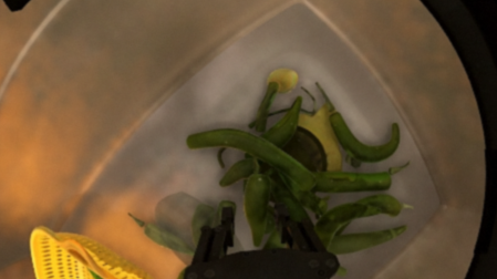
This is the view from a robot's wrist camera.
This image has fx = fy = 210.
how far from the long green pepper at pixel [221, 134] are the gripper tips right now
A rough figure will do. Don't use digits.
seven centimetres

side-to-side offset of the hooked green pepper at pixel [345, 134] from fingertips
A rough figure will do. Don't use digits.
right by nine centimetres

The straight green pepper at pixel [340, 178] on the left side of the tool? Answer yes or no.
no

